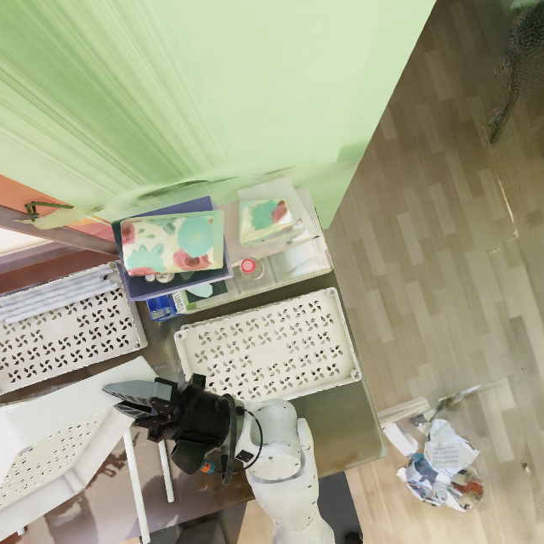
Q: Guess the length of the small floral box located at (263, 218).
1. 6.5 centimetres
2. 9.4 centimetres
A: 2
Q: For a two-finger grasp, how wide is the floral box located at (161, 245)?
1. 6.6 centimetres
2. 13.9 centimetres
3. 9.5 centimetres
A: 3
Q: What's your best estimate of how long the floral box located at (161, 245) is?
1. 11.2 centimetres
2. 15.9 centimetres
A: 2
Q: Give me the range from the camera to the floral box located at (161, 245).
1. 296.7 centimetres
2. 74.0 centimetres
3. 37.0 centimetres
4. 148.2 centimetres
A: 2
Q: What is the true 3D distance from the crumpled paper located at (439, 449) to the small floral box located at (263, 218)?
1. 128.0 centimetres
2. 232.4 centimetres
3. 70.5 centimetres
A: 1
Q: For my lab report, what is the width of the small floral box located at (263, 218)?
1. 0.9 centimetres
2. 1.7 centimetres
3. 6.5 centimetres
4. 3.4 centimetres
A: 3
